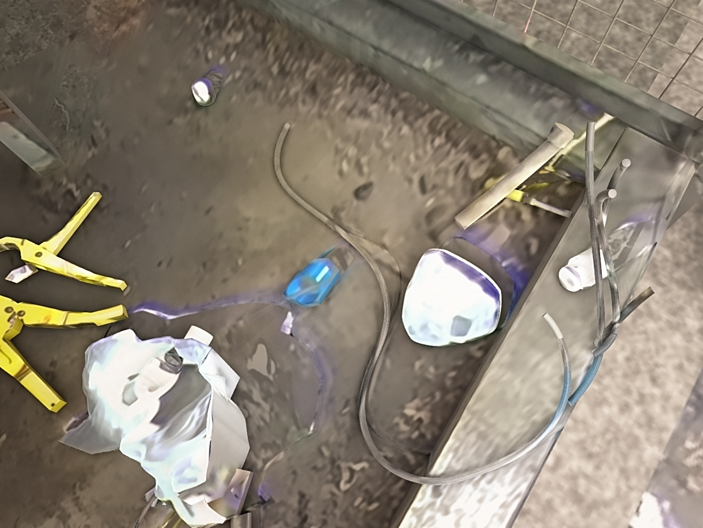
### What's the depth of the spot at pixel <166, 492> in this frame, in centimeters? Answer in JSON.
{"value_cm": 82.4}

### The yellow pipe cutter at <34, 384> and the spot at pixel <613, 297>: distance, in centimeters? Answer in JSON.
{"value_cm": 78.0}

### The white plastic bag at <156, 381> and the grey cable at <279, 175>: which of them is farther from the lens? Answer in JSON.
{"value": "grey cable"}

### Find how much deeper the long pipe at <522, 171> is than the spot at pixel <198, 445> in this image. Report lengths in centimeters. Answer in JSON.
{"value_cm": 16.8}

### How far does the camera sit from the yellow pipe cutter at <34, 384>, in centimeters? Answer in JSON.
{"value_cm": 91.9}

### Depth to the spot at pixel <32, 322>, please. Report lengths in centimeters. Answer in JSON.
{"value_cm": 95.0}

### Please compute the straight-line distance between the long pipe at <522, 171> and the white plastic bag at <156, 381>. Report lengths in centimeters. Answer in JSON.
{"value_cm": 60.2}

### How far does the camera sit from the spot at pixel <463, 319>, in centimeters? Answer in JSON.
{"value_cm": 94.4}

